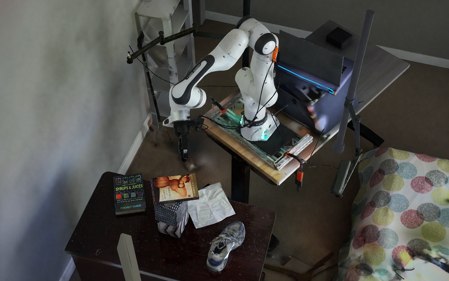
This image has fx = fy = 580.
The black book located at [131, 189] measures 0.15 m across.
The black book located at [131, 189] is at a depth of 2.93 m.
When the tan paperback book located at [170, 185] and the open laptop computer located at [333, 77] are compared by distance to the camera, the closer is the tan paperback book.
The direct distance between the box located at [176, 210] and the tan paperback book located at [170, 185] works out to 0.12 m.
